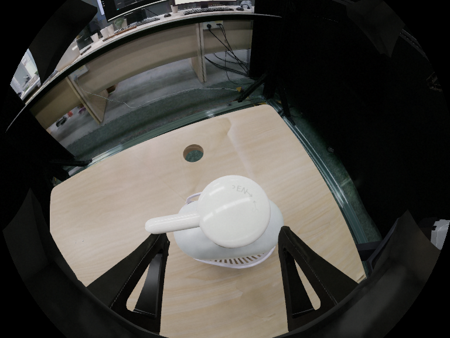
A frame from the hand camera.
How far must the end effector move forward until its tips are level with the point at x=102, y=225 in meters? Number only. 0.117
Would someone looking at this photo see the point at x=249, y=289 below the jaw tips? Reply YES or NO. YES.
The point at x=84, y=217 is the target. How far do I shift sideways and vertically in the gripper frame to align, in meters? left by 0.359 / down by 0.165
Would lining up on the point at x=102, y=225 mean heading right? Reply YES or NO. NO.
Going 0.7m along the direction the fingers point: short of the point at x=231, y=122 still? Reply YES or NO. NO.
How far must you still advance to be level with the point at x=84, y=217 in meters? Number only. 0.124
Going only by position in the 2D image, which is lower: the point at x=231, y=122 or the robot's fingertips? The robot's fingertips.
